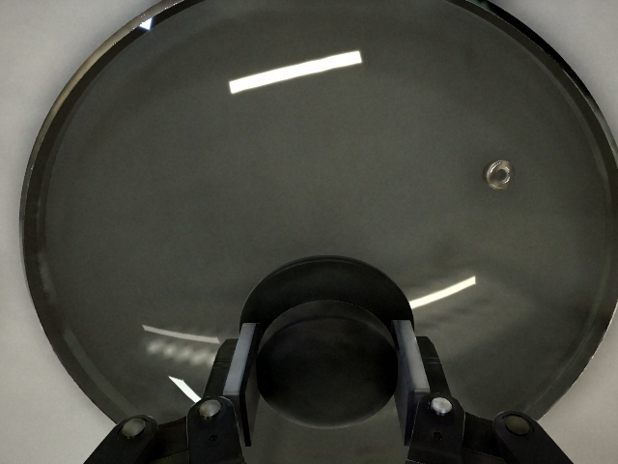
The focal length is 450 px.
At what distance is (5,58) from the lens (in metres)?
0.17

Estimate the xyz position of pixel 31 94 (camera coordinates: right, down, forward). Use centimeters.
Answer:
(-10.3, -5.1, 17.4)

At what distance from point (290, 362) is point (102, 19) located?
13.4 centimetres

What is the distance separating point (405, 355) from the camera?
0.14 meters

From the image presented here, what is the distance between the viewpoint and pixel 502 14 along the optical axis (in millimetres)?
141

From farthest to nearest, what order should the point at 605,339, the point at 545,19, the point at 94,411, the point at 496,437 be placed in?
the point at 94,411 → the point at 605,339 → the point at 545,19 → the point at 496,437

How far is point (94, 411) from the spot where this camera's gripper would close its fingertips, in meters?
0.14

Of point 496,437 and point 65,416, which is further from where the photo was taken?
point 65,416

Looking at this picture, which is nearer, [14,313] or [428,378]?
[428,378]

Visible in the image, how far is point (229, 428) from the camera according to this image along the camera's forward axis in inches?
4.57

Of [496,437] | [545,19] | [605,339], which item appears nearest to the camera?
[496,437]

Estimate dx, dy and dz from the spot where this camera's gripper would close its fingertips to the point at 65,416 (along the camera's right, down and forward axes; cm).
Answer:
(-13.1, 5.5, 7.0)

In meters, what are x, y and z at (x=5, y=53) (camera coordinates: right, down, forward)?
(-0.109, -0.064, 0.168)

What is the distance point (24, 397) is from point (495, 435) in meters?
0.23

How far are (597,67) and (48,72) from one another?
0.20m

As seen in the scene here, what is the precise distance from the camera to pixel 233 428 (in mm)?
116

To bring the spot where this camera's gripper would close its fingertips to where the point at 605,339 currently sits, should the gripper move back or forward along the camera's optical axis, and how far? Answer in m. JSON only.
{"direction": "forward", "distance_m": 0.041}

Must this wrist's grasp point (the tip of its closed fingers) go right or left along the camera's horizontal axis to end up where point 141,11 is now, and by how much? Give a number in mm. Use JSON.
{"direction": "left", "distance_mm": 65}

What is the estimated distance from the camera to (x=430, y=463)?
10.4 cm

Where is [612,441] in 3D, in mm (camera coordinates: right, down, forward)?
(161, 111, 234)

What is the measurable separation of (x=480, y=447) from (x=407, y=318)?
5.5cm

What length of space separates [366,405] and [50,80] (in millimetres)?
162

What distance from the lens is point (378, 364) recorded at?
0.462 ft

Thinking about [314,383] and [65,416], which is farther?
[65,416]

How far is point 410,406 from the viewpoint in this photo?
128 mm

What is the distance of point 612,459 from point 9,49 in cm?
33.9

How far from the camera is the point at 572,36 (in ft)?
0.52
